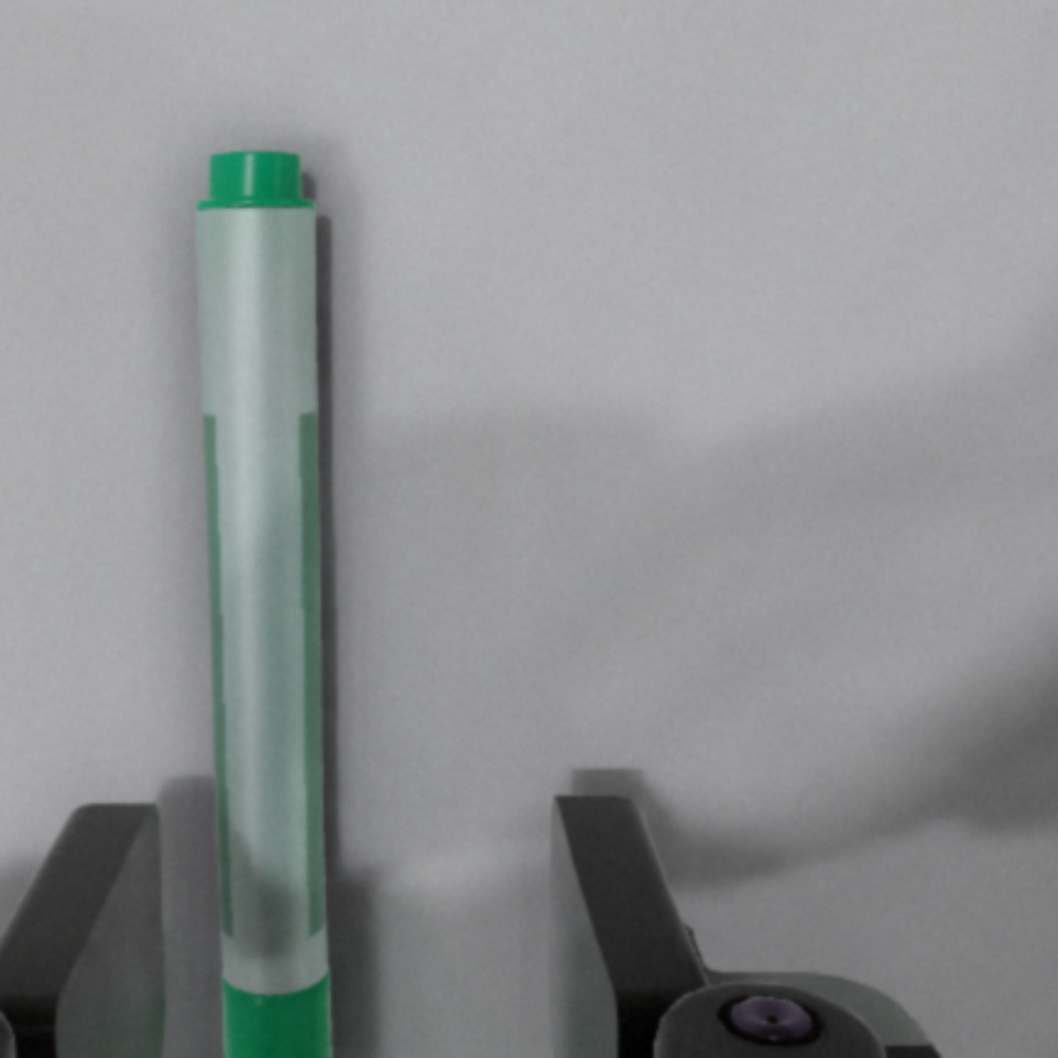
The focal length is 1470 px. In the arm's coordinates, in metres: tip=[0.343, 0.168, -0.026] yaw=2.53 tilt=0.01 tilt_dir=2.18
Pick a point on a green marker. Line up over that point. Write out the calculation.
Green marker: at (282, 691)
Spot straight below the gripper: (360, 827)
Gap right in the image ≈ -0.006 m
Gap up in the image ≈ 0.016 m
Image right, in the arm's axes = (cos(yaw), sin(yaw)) = (cos(2.53), sin(2.53)) = (-0.819, 0.574)
Image up, in the arm's axes = (-sin(yaw), cos(yaw)) = (-0.574, -0.819)
Move = gap right × image right + gap up × image up = -0.006 × (-0.819, 0.574) + 0.016 × (-0.574, -0.819) = (-0.004, -0.017) m
Target = tip + move = (0.343, 0.168) + (-0.004, -0.017) = (0.339, 0.151) m
Length of the move = √((-0.004)² + (-0.017)²) = 0.017 m
Lined up before moving (within 0.02 m)? 0.017 < 0.02, so yes
